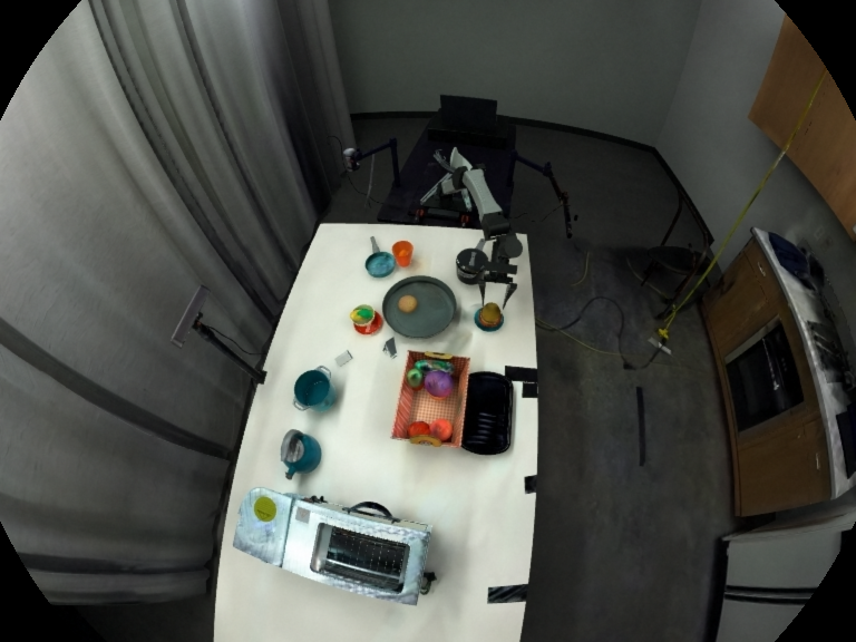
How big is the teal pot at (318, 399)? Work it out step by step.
Actual size ≈ 12.8 cm
Endpoints: (313, 411), (317, 367)
Size in the image = √((317 − 313)² + (411 − 367)²) = 44 px
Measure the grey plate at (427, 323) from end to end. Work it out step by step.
Actual size ≈ 25.0 cm
Endpoints: (382, 307), (456, 307)
Size in the image = 456 − 382 = 74 px
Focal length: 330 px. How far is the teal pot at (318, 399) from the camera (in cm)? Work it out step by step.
Distance = focal length × actual size ÷ size in the image = 330 × 12.8 ÷ 44 = 96.0 cm
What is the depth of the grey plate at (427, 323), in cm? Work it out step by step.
Distance = focal length × actual size ÷ size in the image = 330 × 25.0 ÷ 74 = 111.5 cm
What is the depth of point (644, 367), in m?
1.752
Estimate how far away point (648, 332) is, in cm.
187.9
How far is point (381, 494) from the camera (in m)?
0.809
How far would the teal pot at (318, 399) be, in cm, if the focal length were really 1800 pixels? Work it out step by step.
Distance = focal length × actual size ÷ size in the image = 1800 × 12.8 ÷ 44 = 523.6 cm
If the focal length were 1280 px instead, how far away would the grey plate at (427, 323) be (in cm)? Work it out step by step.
Distance = focal length × actual size ÷ size in the image = 1280 × 25.0 ÷ 74 = 432.4 cm
